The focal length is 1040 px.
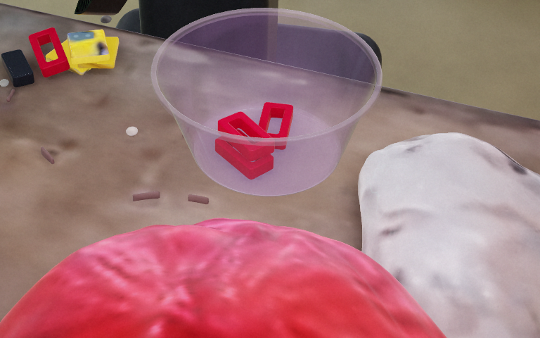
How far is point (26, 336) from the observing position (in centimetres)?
52.6

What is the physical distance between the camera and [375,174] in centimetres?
74.2

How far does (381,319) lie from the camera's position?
532 mm

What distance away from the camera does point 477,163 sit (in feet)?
2.405

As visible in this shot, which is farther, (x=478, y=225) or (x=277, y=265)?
(x=478, y=225)

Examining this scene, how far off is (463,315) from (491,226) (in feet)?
0.222

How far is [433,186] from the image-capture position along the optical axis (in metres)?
0.715

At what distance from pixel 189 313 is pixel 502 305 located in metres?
0.252

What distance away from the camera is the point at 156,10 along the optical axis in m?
1.394

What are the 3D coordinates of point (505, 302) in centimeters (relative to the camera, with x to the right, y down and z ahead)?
(14.9, 8.4, 65.6)

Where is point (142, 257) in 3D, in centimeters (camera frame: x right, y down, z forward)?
(-6.8, 4.7, 55.8)

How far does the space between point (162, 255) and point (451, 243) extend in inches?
8.19

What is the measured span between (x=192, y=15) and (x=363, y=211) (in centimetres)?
72.5

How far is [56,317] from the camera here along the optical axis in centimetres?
52.2

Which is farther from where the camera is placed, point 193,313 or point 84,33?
point 84,33

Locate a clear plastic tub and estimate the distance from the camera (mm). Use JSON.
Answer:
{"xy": [290, 63], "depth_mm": 834}

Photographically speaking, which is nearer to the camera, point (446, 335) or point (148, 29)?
point (446, 335)

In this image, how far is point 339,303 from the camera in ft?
1.722
